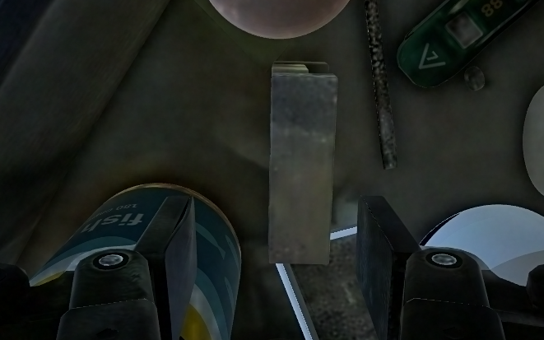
### Quick one: depth of the wooden block at 298,142? Tell me briefly.
Close to 20.5 cm.

### Depth ordering question: the surface at 93,258 in front of the toy car at 452,32 relative to the camera? Write 1 for yes and 0 for no.
1

### What's the depth to the surface at 408,333? Tell me briefly.
6.3 cm, roughly.

### From where this photo was taken, how far away is the surface at 540,122? Tell me briefly.
About 23.8 cm from the camera.

